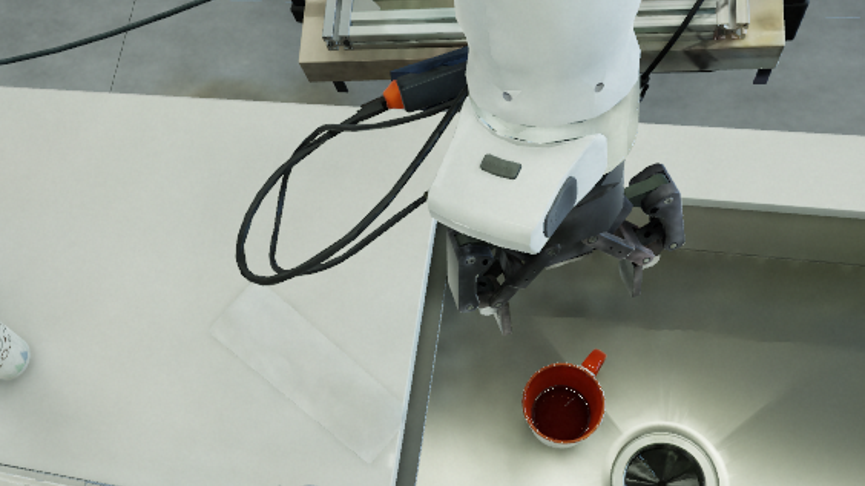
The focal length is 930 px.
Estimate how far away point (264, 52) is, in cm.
218.6
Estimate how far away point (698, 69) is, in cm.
120.0
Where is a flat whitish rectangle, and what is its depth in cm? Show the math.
Location: (286, 364)
Edges: (231, 304), (392, 438)
Apparent span = sqrt((392 - 231)**2 + (438 - 304)**2) = 209 px
Actual span ~ 23.9 cm
Depth = focal length * actual span / apparent span = 930 * 23.9 / 209 = 106.3 cm
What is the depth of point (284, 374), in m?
1.01
